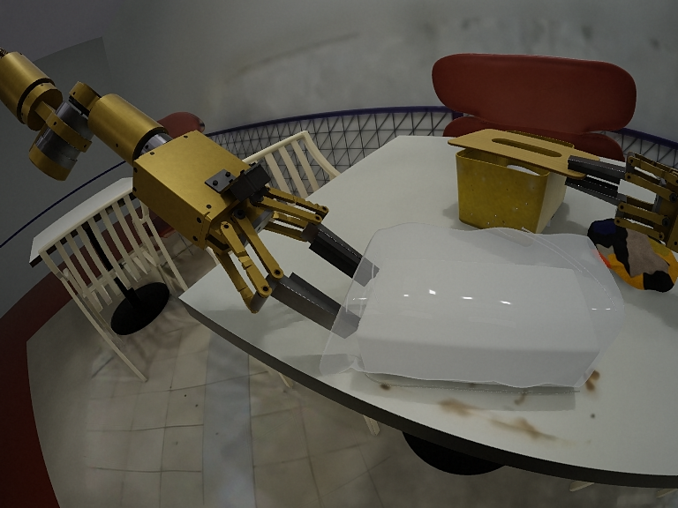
distance from the slatted chair at (104, 280) to the tissue box lid at (479, 143) is roughly 162.2 cm
The scene depth at the tissue box lid at (479, 143) is 36.2 cm.
The photo places the slatted chair at (104, 280) at a depth of 115.1 cm.
From the look of it, the spot at (210, 223) is 20.6 cm from the camera.
Of the pair the plastic wrapper at (426, 274) and the spot at (487, 76), the one farther out is the spot at (487, 76).
Between the spot at (281, 181) and the spot at (240, 194), the object deeper in the scene is the spot at (281, 181).
